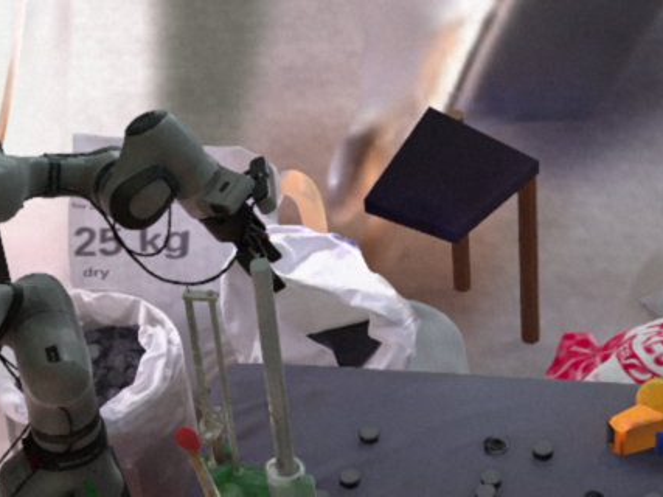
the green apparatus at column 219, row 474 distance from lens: 3.1 metres.
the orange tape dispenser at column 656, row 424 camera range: 3.4 metres.
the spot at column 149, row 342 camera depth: 3.7 metres.
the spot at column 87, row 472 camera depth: 3.3 metres.
